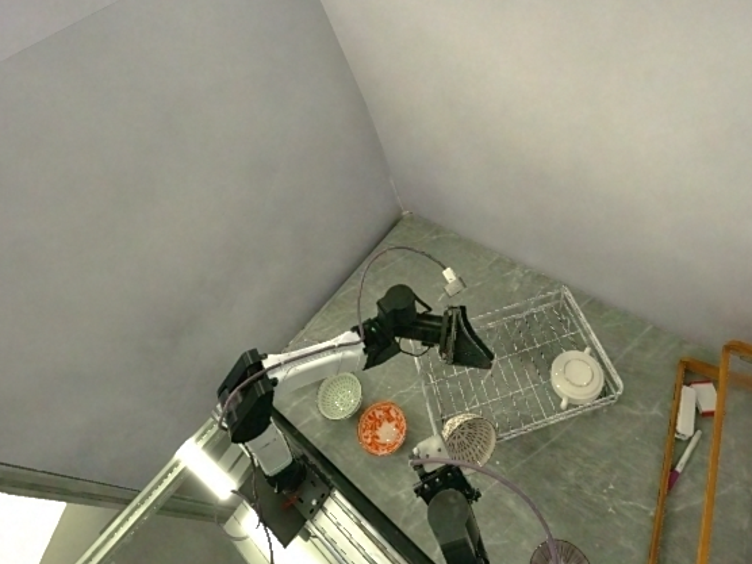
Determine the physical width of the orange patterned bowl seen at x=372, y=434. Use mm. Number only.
116
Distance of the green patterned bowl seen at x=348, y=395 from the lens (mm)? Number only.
1063
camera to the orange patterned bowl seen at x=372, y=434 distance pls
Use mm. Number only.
981
